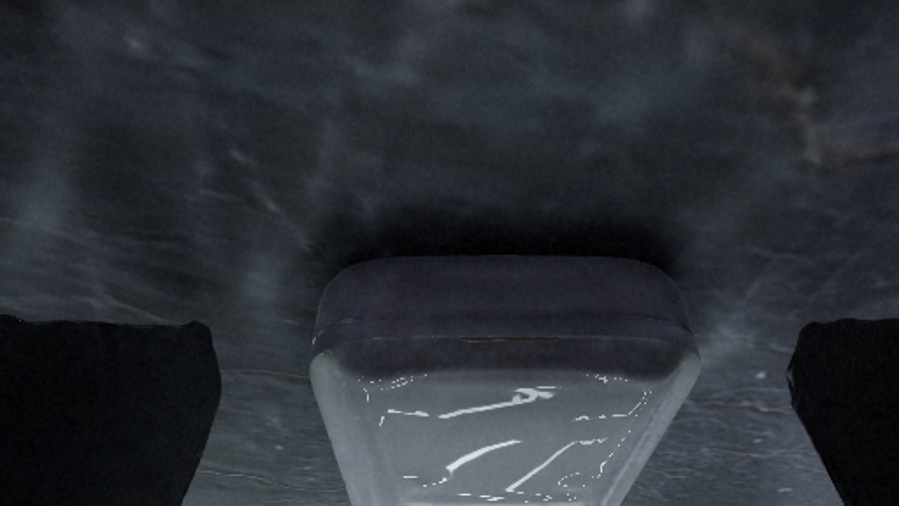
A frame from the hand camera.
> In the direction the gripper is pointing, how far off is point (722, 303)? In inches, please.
Along the tool axis, point (722, 303) sits beyond the tool tip by 0.4 inches.
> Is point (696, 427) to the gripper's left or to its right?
From the hand's current position, point (696, 427) is to the right.
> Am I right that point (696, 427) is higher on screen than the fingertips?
No.
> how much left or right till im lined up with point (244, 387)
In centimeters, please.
The side offset from the fingertips to point (244, 387) works out to 4.2 centimeters to the left.
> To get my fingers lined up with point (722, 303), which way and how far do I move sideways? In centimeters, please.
The horizontal offset in the image from the tool tip to point (722, 303) is 3.2 centimeters to the right.
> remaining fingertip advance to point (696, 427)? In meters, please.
The gripper's remaining advance to be level with point (696, 427) is 0.021 meters.
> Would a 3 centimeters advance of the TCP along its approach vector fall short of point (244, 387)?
No
